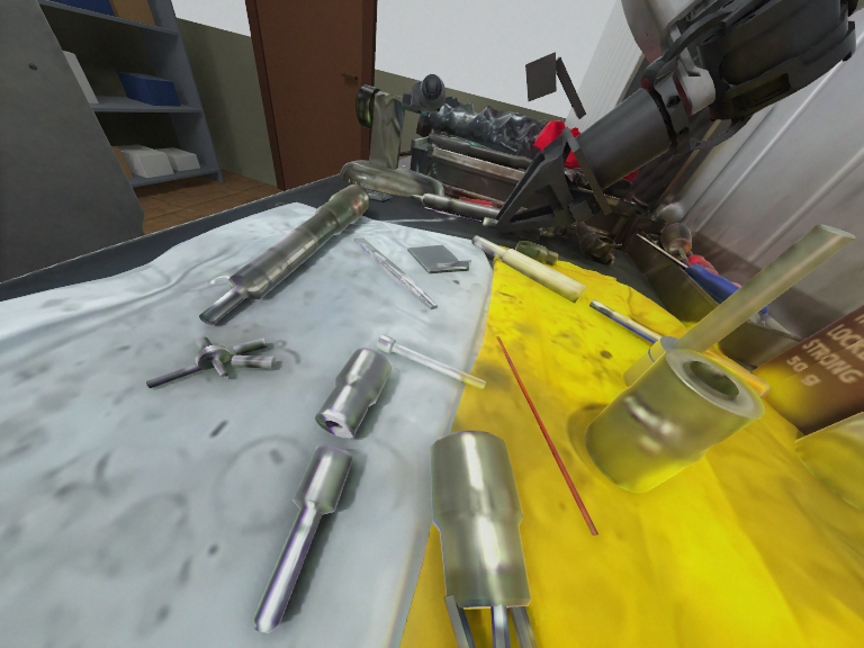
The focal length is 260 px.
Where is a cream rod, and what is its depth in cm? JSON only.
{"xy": [551, 282], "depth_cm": 23.3}
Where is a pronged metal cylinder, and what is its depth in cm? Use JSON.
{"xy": [475, 524], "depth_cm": 7.4}
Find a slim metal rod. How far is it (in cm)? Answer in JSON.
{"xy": [385, 341], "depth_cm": 14.2}
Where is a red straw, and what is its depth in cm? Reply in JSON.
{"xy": [576, 494], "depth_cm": 10.6}
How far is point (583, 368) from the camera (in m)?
0.17
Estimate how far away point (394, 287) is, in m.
0.19
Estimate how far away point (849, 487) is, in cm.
13.1
